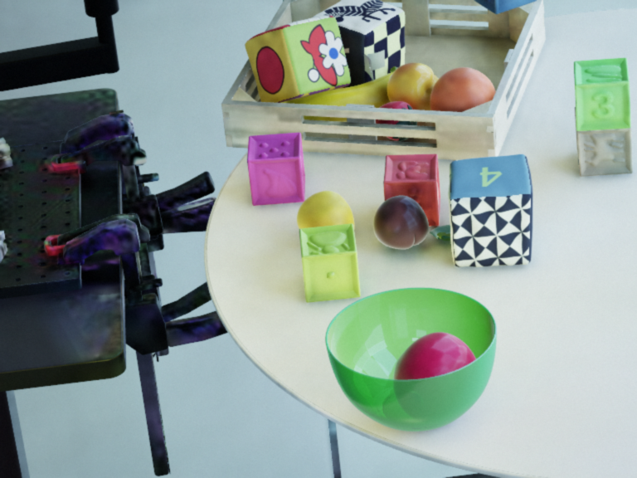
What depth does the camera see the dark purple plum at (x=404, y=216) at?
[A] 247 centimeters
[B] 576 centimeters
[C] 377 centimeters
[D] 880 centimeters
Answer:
A
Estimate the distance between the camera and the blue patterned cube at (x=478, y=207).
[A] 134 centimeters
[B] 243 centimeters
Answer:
B
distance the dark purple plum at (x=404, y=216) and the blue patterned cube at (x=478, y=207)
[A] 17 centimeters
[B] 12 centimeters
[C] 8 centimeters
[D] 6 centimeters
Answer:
C
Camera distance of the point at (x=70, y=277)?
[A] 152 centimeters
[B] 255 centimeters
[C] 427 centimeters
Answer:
B
